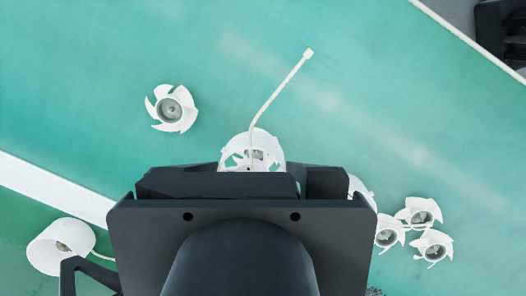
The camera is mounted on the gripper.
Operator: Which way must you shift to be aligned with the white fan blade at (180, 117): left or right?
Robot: left
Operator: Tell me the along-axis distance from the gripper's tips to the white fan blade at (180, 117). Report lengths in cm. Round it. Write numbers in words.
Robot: five centimetres
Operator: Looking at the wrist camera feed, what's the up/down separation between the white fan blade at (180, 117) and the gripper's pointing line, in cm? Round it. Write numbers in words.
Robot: three centimetres up
